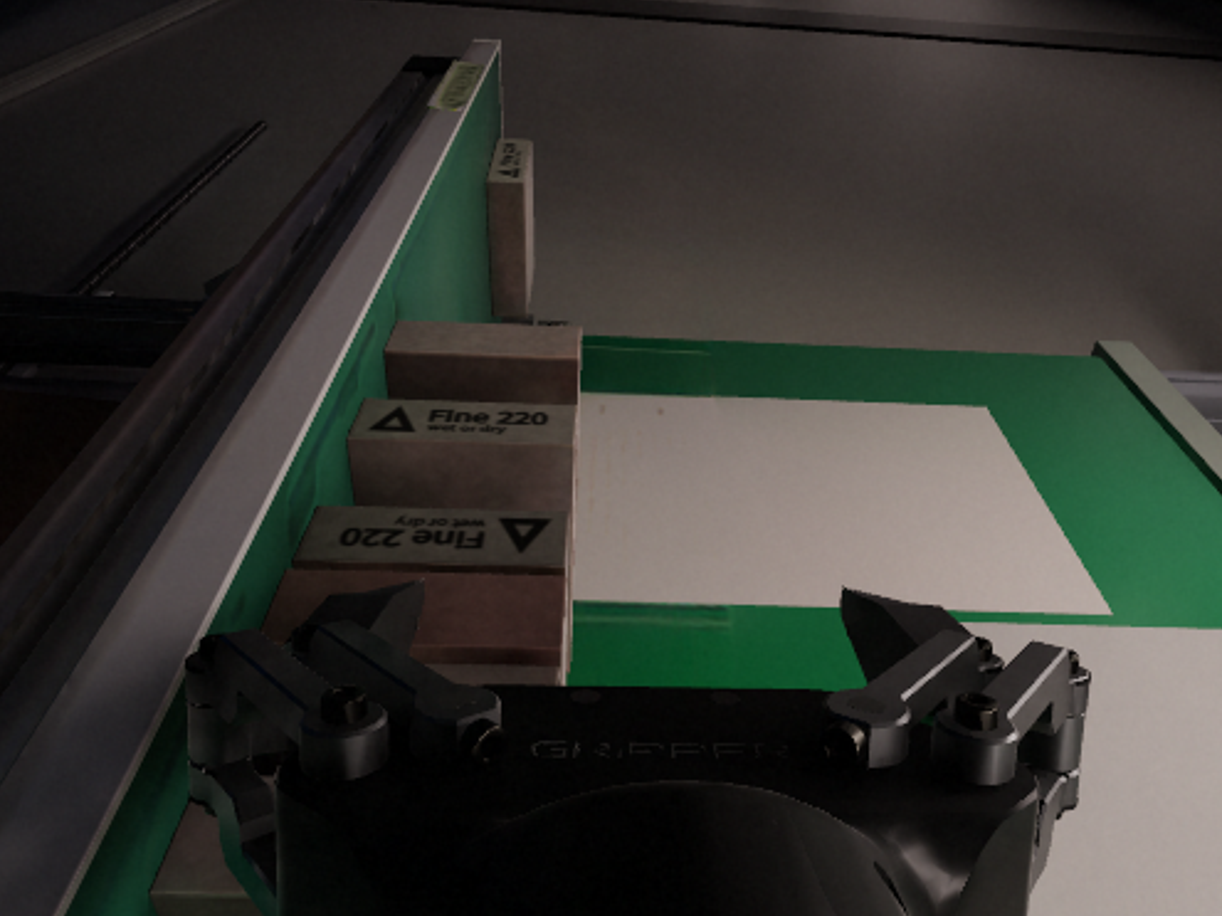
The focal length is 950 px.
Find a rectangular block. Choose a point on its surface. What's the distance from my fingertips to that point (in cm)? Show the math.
Where the fingertips would meet: at (632, 579), depth: about 23.2 cm
Rectangular block: at (517, 169), depth: about 60.4 cm
Ahead = object depth - fingertip depth = 60.4 - 23.2 = 37.2 cm
Right of the fingertips: about -8.1 cm
Down from the fingertips: about -20.2 cm
Total distance = sqrt(ahead^2 + right^2 + down^2) = sqrt(37.2^2 + (-8.1)^2 + (-20.2)^2) = 43.1 cm
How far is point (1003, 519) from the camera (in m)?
0.57
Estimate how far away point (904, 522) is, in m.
0.56
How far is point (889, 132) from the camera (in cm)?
157.2
